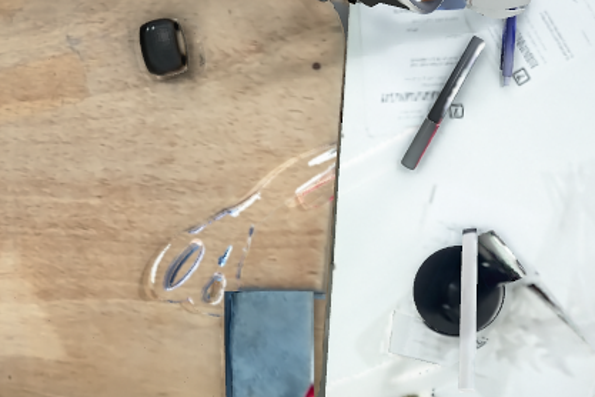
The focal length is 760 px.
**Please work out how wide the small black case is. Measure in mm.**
42 mm

